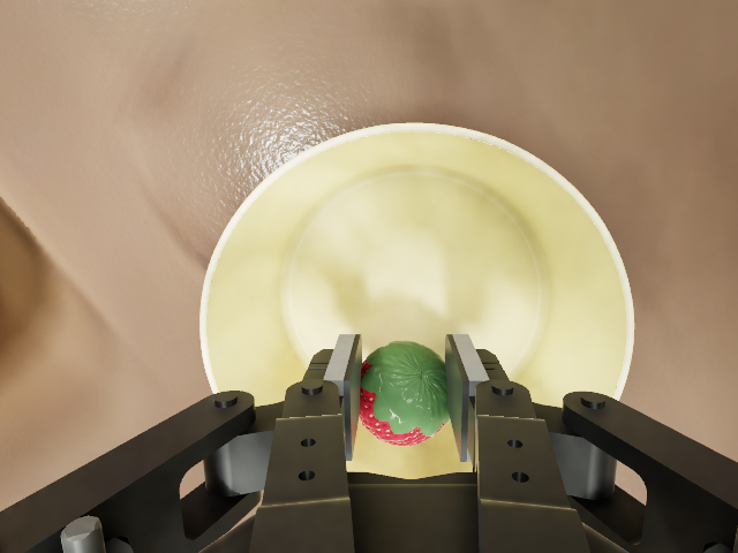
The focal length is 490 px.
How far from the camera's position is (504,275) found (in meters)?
0.170

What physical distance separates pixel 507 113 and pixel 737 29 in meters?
0.072

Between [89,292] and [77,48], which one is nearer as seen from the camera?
[77,48]

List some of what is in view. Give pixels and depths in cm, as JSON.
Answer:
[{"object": "strawberry", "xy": [386, 385], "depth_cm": 14.4}]

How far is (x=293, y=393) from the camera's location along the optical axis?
0.112m

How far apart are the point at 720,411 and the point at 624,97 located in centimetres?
12.2

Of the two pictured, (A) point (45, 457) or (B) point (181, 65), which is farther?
(A) point (45, 457)

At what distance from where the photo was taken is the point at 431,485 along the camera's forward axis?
0.081m

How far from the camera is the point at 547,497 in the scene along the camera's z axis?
0.222 feet

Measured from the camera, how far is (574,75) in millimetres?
155

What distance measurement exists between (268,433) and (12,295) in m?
0.150

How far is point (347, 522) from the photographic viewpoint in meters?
0.061

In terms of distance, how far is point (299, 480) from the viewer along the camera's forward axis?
73 mm

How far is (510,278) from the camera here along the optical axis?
170mm

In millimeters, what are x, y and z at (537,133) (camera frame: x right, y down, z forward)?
(56, -47, 161)

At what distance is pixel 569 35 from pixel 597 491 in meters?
0.132

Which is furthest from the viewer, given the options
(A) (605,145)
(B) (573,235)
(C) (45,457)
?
(C) (45,457)

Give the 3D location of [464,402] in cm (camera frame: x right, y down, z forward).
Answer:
(2.3, 3.1, 12.0)
